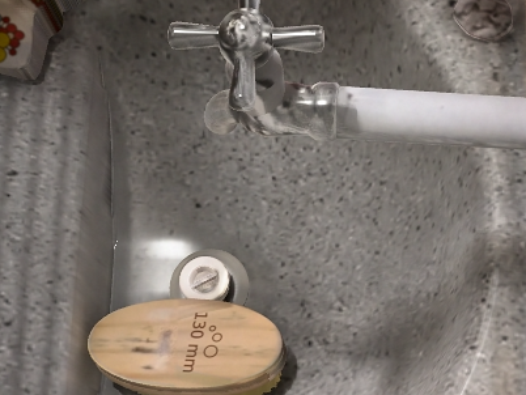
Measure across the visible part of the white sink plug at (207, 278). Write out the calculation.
Actual size ≈ 3.5 cm
Opposite edges: (179, 278), (228, 278)
Size in the image = 228 - 179 = 49 px
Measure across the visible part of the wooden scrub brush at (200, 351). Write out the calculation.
Actual size ≈ 13.5 cm
Opposite edges: (89, 351), (286, 351)
Size in the image = 286 - 89 = 197 px
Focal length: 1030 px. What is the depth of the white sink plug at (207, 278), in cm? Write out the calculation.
Depth = focal length · actual size / size in the image = 1030 · 3.5 / 49 = 73.6 cm
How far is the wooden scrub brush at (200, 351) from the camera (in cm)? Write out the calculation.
Depth = focal length · actual size / size in the image = 1030 · 13.5 / 197 = 70.6 cm
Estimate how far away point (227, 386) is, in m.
0.672
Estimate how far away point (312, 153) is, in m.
0.742
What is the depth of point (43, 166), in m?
0.700
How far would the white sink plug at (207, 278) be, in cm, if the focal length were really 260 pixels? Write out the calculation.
Depth = focal length · actual size / size in the image = 260 · 3.5 / 49 = 18.6 cm
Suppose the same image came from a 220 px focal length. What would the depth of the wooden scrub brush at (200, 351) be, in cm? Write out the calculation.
Depth = focal length · actual size / size in the image = 220 · 13.5 / 197 = 15.1 cm
